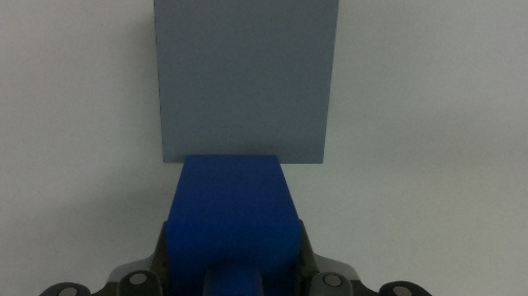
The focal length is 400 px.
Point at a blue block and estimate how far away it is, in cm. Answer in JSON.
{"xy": [215, 196], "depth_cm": 15.0}
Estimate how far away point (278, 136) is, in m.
0.220
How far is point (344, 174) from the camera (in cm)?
31.6
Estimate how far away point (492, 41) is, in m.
0.277
